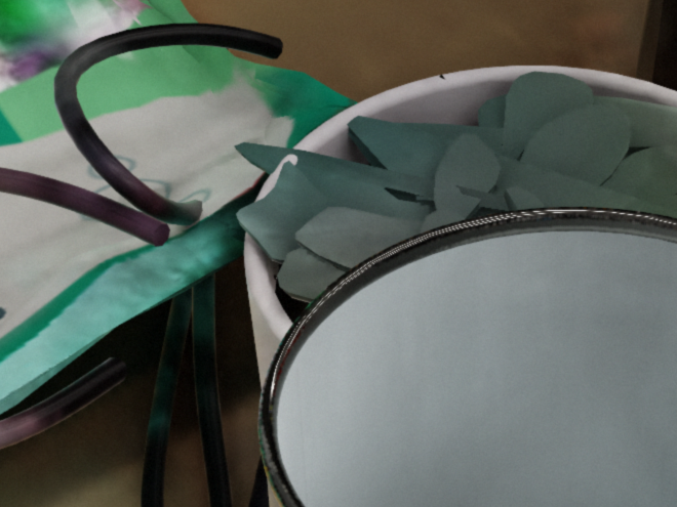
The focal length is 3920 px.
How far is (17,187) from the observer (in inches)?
22.34

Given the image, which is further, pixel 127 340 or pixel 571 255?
pixel 127 340

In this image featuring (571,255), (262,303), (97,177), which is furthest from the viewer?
(97,177)

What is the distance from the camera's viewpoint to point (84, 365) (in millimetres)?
620

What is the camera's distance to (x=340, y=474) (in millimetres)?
501

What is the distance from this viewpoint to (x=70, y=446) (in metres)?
0.605

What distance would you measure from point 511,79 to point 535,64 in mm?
93

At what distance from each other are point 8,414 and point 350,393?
0.128m

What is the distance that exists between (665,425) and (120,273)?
11.0cm

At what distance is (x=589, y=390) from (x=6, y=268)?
131 millimetres

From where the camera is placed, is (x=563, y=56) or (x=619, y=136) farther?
(x=563, y=56)

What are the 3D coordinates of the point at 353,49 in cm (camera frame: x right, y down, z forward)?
(0.3, -3.5, 68.0)

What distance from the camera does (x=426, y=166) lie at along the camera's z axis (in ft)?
1.858

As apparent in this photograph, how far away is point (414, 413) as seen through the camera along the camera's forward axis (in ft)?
1.661

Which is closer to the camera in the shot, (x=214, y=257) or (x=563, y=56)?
(x=214, y=257)

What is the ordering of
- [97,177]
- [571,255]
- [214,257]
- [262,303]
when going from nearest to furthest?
[571,255] < [262,303] < [214,257] < [97,177]

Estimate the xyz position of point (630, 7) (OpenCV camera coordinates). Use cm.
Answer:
(5.1, -4.3, 68.7)

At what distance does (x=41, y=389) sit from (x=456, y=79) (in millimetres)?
86

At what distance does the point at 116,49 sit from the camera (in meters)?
0.600

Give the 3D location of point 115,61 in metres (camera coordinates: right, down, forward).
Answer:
(-0.037, -0.032, 0.655)

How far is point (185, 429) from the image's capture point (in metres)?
0.607

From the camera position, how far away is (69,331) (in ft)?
1.911

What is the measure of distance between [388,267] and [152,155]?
0.154 m
